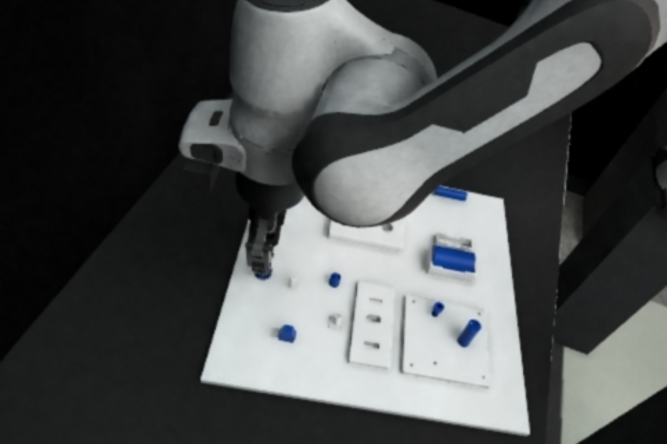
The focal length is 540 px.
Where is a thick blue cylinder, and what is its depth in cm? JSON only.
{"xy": [442, 257], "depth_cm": 72.8}
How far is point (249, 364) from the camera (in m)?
0.611
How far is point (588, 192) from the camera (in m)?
2.093
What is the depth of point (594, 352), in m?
1.345
